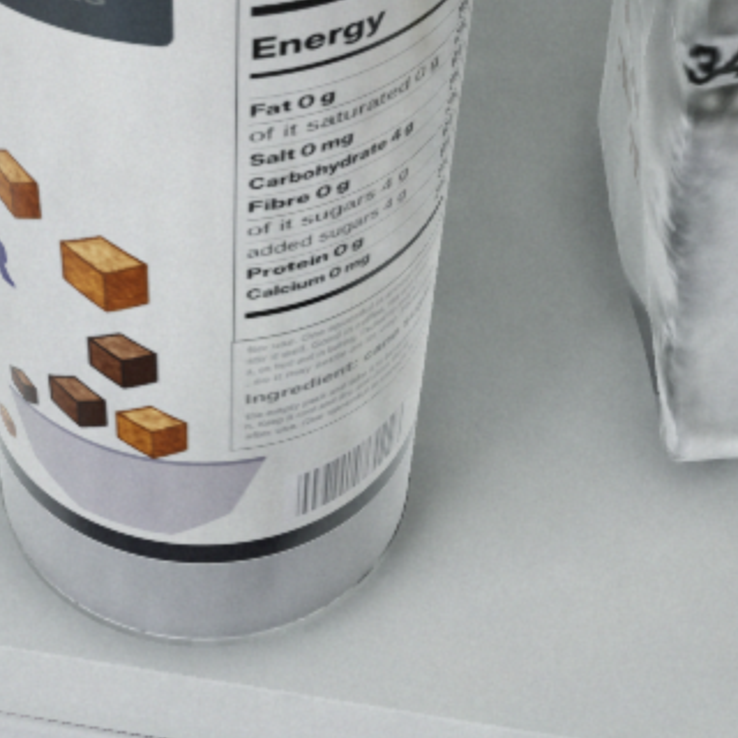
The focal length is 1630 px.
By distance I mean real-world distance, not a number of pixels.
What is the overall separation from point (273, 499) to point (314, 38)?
0.092m

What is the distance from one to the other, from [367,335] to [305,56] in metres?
0.060

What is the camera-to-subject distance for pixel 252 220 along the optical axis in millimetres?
212

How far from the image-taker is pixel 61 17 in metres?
0.188

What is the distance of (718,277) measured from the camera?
278 millimetres

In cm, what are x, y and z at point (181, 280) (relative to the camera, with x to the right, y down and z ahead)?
(-2.5, -1.2, 21.9)

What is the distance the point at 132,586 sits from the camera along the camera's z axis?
0.278 meters

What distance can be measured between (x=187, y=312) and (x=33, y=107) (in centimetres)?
3.8

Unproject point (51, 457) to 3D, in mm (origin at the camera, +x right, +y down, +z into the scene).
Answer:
(-51, 14, 260)

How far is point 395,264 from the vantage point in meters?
0.236

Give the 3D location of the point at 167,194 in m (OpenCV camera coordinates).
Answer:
(-0.026, -0.022, 0.206)

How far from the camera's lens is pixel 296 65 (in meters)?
0.194

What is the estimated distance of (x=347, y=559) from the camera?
0.943 ft

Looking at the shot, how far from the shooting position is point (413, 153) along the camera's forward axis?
221 millimetres

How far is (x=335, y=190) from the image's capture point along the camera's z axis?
0.214 m
